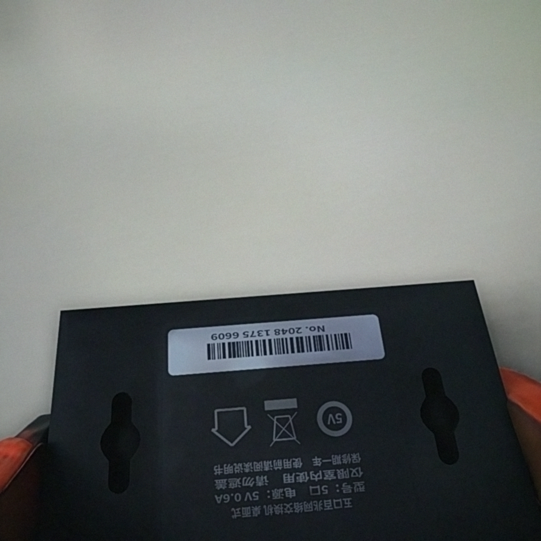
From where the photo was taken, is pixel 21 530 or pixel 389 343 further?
pixel 389 343

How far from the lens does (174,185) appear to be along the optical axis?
0.16m

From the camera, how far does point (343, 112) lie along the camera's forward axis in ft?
0.59

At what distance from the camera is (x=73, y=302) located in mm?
145

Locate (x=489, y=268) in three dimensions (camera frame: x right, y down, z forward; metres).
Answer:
(0.057, -0.001, 0.156)

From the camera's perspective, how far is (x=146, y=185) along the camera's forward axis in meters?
0.16

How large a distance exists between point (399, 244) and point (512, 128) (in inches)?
2.25

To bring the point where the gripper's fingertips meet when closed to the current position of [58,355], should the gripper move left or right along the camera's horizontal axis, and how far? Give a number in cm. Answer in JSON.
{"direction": "left", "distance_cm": 4.2}

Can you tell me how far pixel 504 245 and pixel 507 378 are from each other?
50 mm

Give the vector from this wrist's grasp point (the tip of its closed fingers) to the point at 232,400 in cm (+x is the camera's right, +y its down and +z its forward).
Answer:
(-0.9, -0.8, -1.4)

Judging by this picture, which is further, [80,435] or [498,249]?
[498,249]

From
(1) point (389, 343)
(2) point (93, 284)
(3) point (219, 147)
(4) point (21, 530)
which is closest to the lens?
(4) point (21, 530)

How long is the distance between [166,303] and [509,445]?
68 millimetres

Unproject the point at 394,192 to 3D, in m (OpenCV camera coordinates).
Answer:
(0.034, -0.022, 0.166)

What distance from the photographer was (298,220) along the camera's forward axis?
160 mm

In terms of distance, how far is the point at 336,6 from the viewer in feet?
0.67

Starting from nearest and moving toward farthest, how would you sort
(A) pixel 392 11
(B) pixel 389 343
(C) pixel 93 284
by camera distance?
(B) pixel 389 343, (C) pixel 93 284, (A) pixel 392 11

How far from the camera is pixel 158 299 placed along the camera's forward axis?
0.480 feet

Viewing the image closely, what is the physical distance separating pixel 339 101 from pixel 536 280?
7.7 centimetres

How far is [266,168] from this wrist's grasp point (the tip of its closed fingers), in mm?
75

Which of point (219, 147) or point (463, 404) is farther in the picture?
point (219, 147)

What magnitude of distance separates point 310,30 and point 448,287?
0.11 m

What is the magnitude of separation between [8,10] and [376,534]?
189mm

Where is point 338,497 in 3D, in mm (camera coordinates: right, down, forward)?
(11, 38, 100)

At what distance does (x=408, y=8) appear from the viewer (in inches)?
8.04

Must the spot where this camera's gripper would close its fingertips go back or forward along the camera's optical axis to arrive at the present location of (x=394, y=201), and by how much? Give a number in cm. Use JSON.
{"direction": "forward", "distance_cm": 4.2}

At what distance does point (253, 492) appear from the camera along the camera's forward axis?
10.1cm
